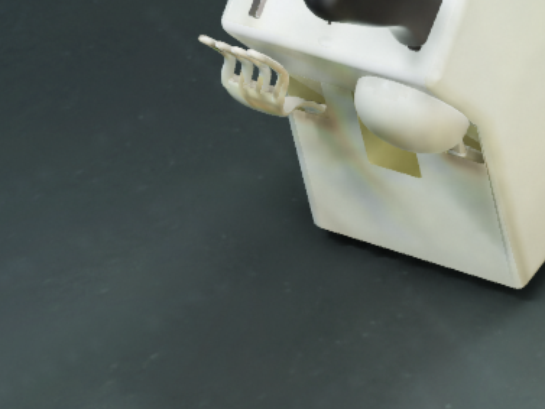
Could you figure out which of point [20, 32] and the toy spoon seen at [393, 122] is farther away?

Point [20, 32].

From where this photo was taken, how far away is point [23, 85], in mm?

1212 millimeters.

camera to the toy fork seen at [233, 83] distance pls
Use mm.

1067 millimeters.

